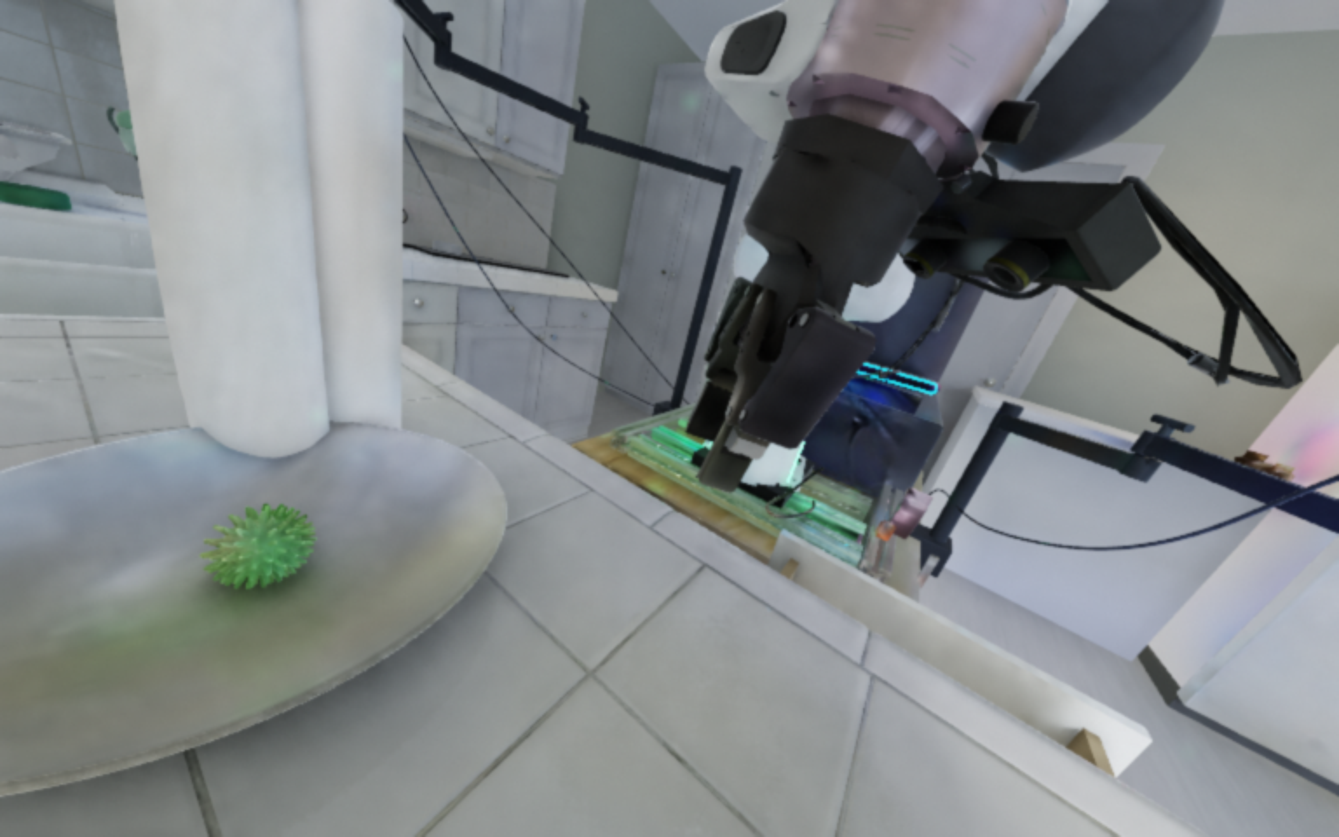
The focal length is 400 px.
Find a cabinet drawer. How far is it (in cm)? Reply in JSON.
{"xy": [438, 302], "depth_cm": 149.4}
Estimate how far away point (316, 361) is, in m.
0.25
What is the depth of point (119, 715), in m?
0.12
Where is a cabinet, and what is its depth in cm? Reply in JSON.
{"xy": [567, 339], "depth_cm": 208.7}
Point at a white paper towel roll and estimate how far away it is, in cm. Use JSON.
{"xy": [272, 176], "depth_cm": 20.7}
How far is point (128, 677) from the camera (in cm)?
14.0
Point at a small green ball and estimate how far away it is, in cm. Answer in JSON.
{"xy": [283, 536], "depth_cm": 18.3}
